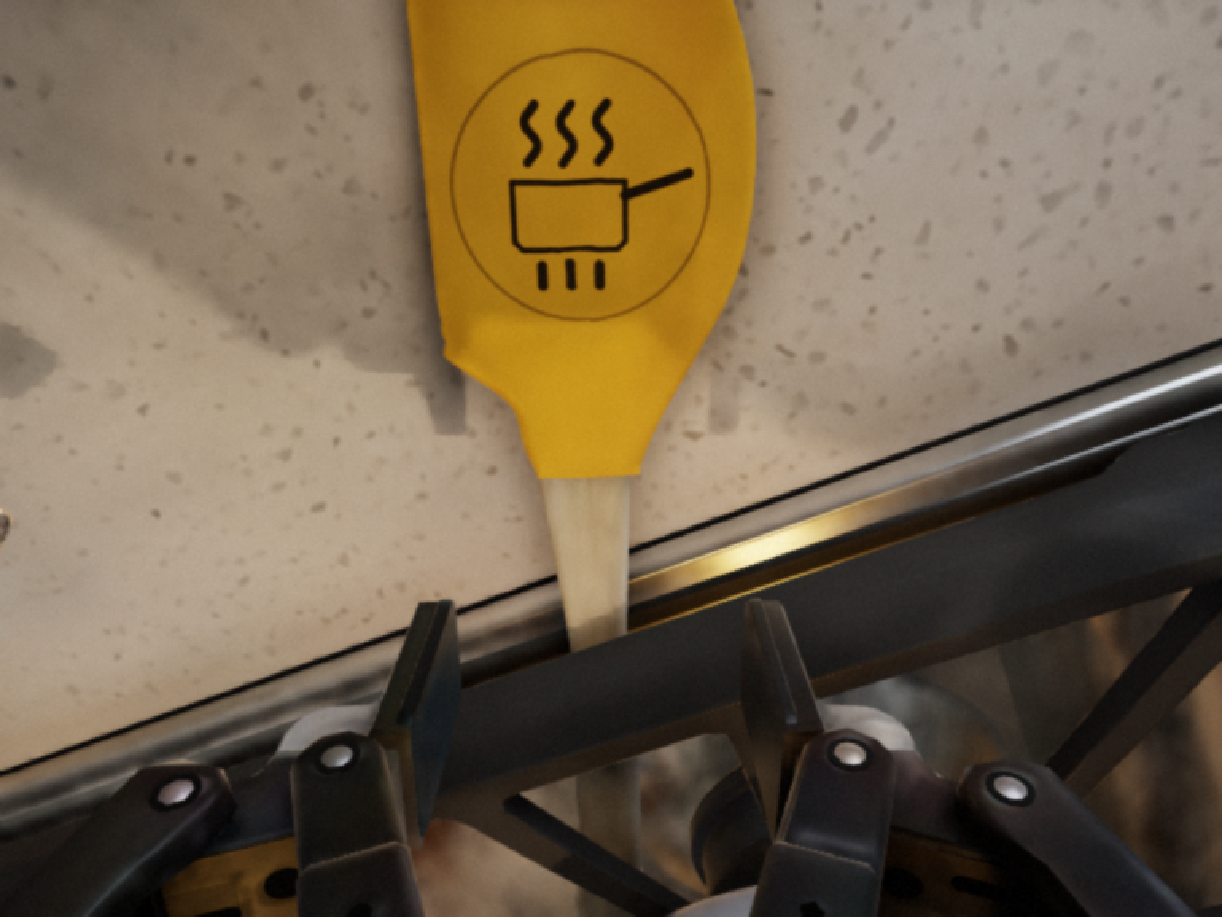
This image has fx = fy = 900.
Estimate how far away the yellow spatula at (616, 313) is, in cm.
18.1
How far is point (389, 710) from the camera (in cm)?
13.0
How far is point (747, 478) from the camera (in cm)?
21.7
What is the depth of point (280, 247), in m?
0.186
